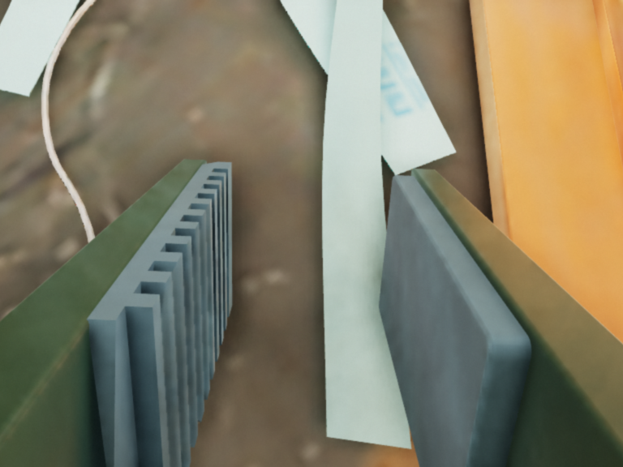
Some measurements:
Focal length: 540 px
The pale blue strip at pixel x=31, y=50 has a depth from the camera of 0.11 meters.
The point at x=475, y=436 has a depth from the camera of 0.04 meters.
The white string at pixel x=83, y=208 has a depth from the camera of 0.10 meters.
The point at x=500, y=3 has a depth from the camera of 0.11 meters.
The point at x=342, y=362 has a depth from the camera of 0.09 meters.
